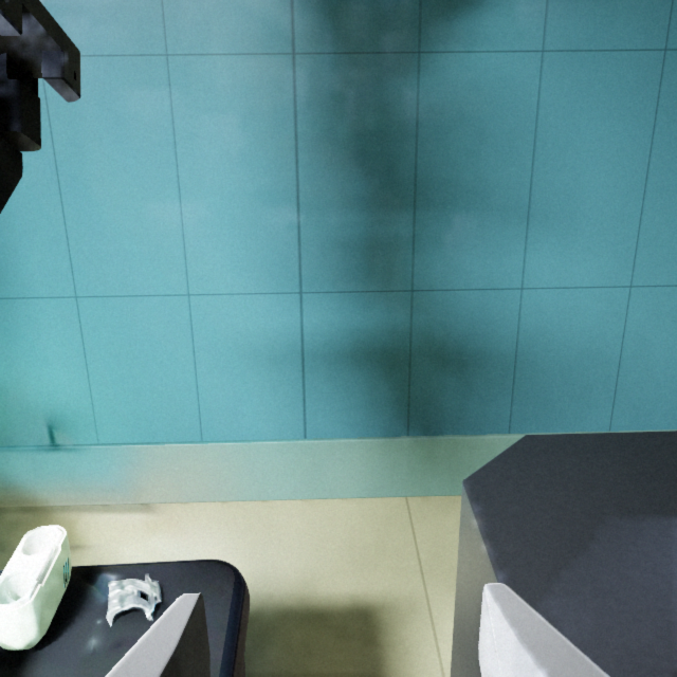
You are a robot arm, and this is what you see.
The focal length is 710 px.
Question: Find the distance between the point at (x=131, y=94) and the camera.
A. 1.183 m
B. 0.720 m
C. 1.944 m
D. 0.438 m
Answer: B

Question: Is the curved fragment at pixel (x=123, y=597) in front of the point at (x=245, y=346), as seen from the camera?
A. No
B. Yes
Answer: B

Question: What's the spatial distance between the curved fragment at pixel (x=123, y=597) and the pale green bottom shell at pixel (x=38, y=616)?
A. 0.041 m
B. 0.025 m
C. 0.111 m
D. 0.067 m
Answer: A

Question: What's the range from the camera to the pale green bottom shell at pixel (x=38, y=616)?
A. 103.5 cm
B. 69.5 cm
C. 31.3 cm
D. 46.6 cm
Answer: C

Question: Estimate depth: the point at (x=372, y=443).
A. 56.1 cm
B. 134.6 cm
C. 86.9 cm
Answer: C

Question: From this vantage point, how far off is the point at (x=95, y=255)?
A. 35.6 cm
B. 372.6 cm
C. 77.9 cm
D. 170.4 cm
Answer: C

